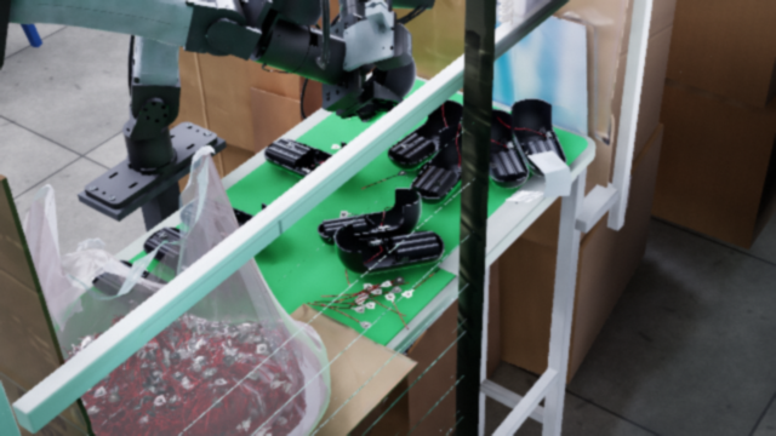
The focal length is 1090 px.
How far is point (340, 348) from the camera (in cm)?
125.2
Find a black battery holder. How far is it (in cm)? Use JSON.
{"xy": [298, 159], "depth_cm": 151.3}
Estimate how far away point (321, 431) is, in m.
1.147
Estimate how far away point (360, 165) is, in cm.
98.8
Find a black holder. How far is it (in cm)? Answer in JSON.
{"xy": [534, 114], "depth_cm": 158.1}
